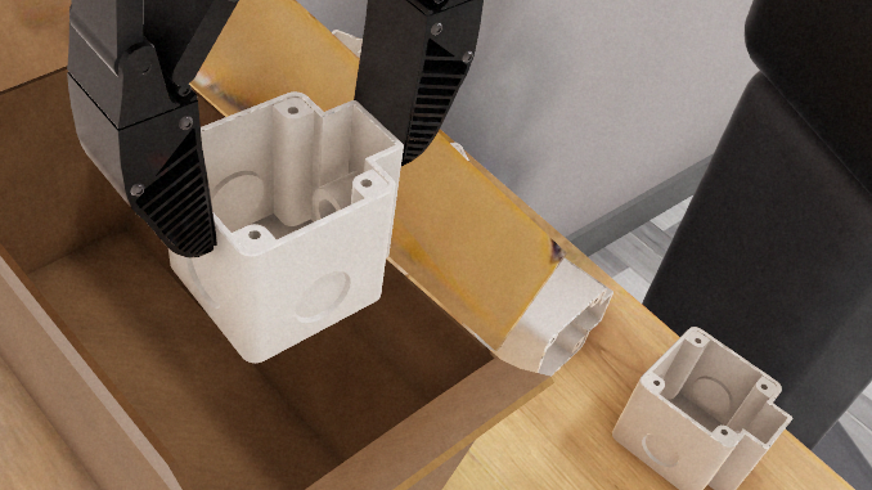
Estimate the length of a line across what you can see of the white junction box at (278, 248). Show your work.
Actual span ≈ 8.9 cm
Endpoints: (262, 361), (302, 94)
Span in the image = √((302 - 262)² + (361 - 94)²) = 270 px
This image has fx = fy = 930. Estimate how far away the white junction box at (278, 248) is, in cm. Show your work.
Depth = focal length × actual span / span in the image = 930 × 8.9 / 270 = 30.7 cm
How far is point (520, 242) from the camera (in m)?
0.396
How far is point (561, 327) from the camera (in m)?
0.492
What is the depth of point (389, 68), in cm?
29.0
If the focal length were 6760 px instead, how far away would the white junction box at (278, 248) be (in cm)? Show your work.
Depth = focal length × actual span / span in the image = 6760 × 8.9 / 270 = 222.8 cm
